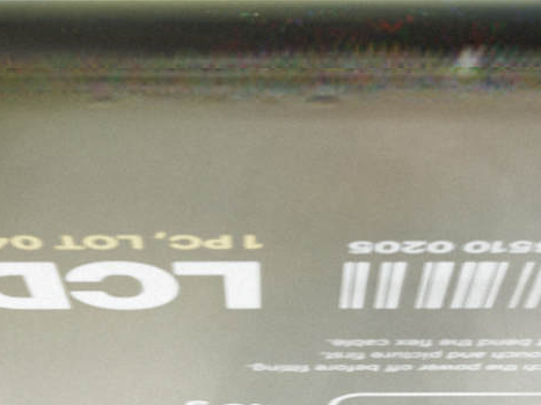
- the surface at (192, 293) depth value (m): 0.111
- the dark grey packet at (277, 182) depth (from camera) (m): 0.093
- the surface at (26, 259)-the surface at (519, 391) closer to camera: surface at (26, 259)
